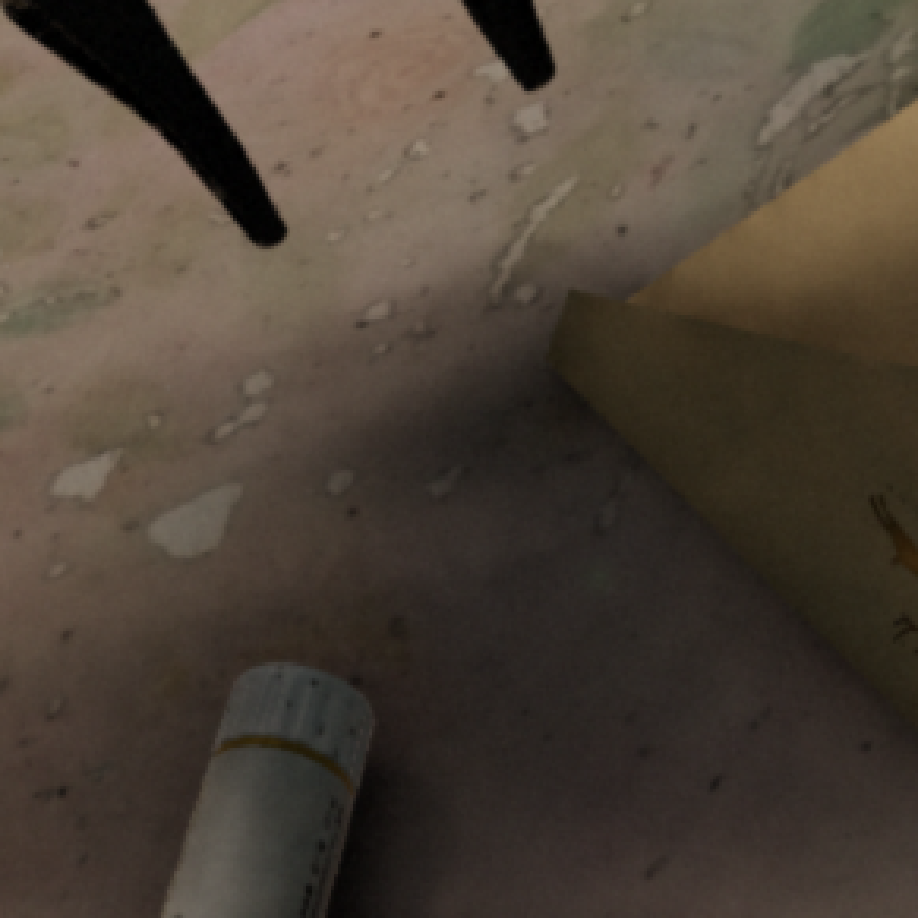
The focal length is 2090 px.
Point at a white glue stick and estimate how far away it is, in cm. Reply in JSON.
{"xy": [269, 831], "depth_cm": 33.1}
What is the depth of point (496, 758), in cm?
35.6
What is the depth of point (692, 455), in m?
0.381
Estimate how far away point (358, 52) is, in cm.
53.6
